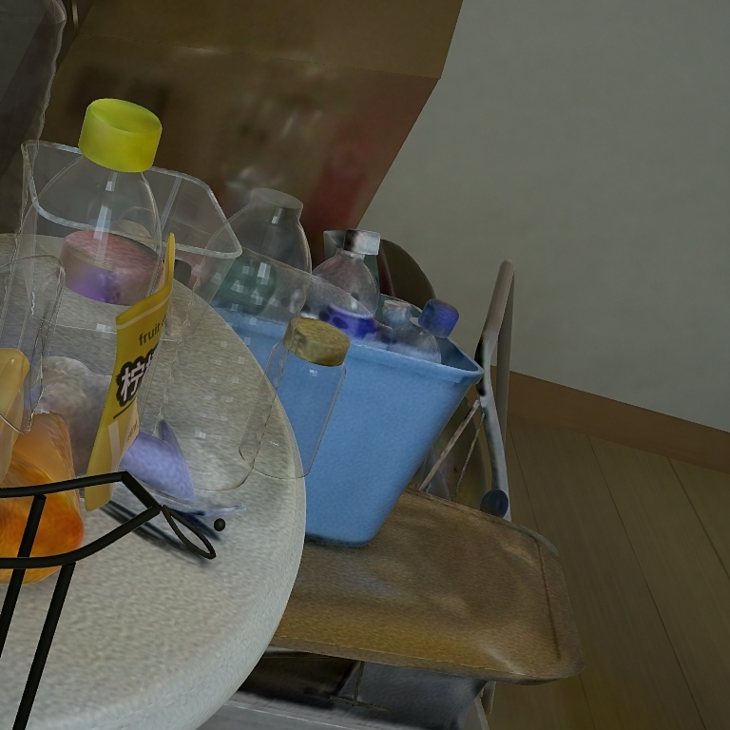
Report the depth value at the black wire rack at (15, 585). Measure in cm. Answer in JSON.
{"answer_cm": 41.9}
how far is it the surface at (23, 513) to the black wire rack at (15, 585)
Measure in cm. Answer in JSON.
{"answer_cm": 14.8}
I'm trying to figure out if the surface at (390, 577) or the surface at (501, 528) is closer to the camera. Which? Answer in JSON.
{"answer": "surface at (390, 577)"}
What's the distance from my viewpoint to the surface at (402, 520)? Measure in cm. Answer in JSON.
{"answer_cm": 134.8}
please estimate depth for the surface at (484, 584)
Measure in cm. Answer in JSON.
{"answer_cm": 124.4}
